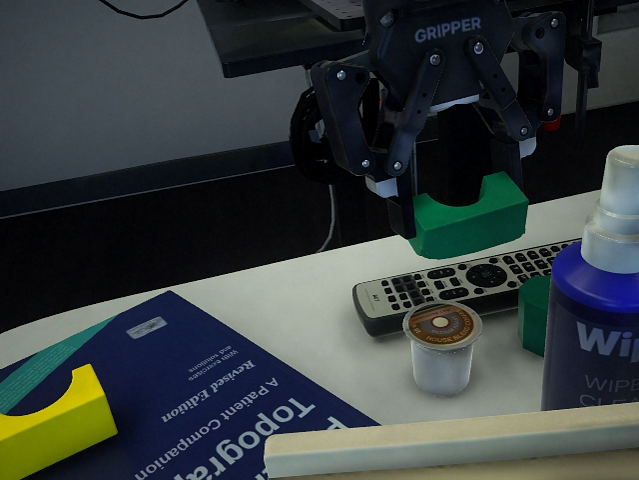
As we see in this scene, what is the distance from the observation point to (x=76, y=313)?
52.6 cm

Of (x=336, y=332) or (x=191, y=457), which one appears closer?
(x=191, y=457)

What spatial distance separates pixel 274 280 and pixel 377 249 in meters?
0.098

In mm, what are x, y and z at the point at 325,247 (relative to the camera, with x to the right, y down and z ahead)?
(21, 25, 2013)

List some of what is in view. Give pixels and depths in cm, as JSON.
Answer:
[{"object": "small cup", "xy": [452, 338], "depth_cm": 36.5}, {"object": "green arch block", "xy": [497, 190], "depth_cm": 34.8}, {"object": "yellow arch block", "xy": [52, 437], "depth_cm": 30.1}]

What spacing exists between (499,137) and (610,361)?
0.499 feet

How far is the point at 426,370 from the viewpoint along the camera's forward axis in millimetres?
381

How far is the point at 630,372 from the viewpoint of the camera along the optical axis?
0.252 m

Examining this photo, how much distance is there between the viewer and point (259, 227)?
2.192m

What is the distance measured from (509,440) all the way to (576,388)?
0.332 feet

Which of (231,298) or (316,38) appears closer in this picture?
(231,298)

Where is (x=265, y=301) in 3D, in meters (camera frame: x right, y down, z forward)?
(-0.045, 0.051, 0.504)

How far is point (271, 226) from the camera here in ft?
7.174

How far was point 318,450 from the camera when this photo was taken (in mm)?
186

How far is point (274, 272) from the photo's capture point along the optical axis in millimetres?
540

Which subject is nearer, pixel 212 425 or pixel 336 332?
pixel 212 425

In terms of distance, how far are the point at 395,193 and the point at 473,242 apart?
5.5 centimetres

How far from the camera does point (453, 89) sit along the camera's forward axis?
32.2cm
